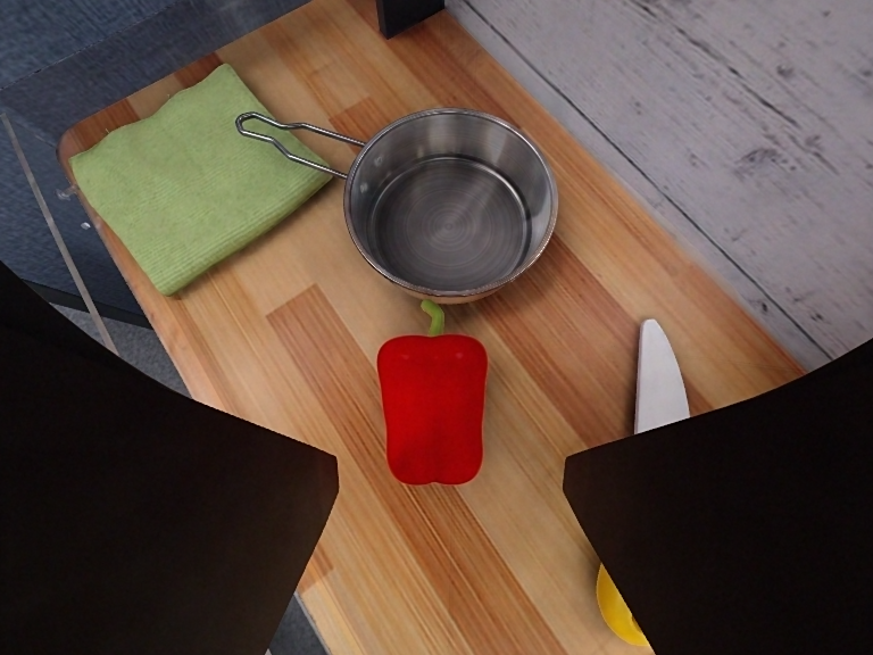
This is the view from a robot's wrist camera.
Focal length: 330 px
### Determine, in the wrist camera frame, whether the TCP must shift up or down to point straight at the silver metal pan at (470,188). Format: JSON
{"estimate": "up"}

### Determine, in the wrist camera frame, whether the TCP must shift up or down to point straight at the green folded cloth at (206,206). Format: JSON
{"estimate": "up"}

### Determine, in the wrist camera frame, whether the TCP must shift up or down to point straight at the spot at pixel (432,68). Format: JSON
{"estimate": "up"}

